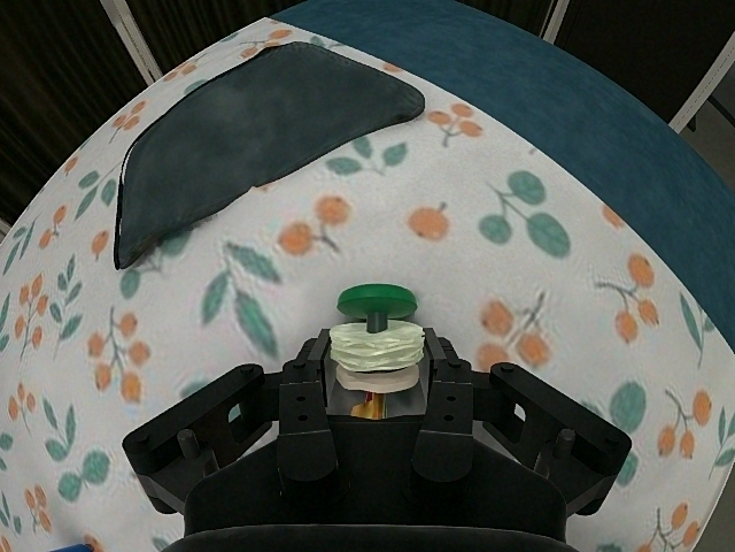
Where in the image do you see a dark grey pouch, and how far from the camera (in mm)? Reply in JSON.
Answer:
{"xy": [246, 130], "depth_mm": 216}

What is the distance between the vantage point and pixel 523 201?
19.5 centimetres

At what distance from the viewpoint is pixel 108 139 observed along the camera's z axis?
0.810 feet

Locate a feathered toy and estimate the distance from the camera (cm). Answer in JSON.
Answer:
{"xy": [373, 347], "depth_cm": 12.7}

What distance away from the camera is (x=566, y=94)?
0.24 m

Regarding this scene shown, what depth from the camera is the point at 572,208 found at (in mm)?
193

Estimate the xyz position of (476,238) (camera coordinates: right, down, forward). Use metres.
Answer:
(0.065, -0.022, 0.186)

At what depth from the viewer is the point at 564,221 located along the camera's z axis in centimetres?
18.9

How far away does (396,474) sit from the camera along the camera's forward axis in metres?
0.06

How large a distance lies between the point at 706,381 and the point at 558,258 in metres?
0.17

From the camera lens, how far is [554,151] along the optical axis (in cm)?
21.4

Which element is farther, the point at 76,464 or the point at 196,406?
the point at 76,464

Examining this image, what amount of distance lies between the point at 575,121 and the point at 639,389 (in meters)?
0.23

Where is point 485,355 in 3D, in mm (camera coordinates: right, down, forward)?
(62, 42, 160)

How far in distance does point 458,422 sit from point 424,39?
0.35m

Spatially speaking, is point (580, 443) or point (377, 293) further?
point (377, 293)

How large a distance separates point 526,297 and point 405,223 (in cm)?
8.3

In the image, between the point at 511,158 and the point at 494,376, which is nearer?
the point at 494,376

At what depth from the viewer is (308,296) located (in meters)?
0.18
